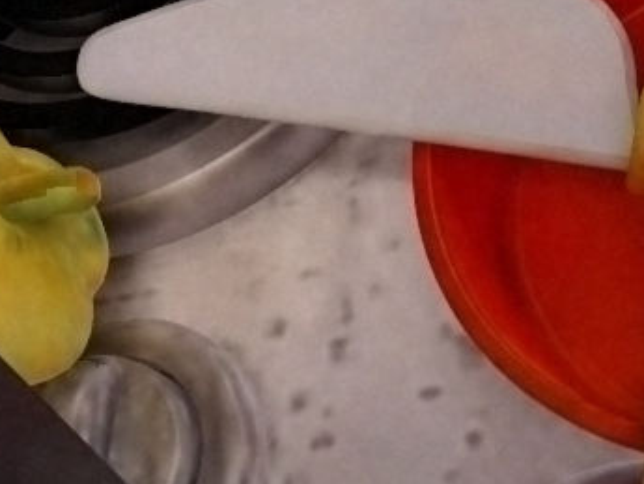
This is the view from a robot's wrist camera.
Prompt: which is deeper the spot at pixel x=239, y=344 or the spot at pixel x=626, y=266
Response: the spot at pixel x=239, y=344

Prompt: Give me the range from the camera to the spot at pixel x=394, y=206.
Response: 24.1 cm

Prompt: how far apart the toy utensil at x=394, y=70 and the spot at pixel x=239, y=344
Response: 7.1 cm

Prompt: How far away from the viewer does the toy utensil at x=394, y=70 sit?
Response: 18.8 cm

